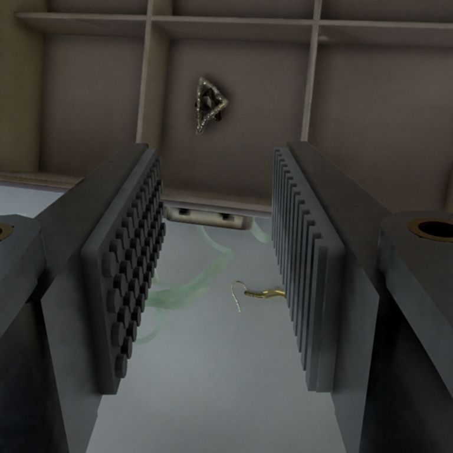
In its own frame, the gripper should go toward the mint green ribbon necklace at (187, 294) by 0.02 m left and 0.10 m down.
The triangular earring at (211, 104) sits 0.23 m from the camera.
In the pointing direction, the distance still to close between the jaws and the mint green ribbon necklace at (187, 294) is 0.12 m.
To center on pixel (198, 171), the arm must translate left.
Distance from the claw tips to pixel (156, 20) is estimated at 0.14 m.
Pixel (202, 180) is located 0.14 m from the end effector's fingertips.
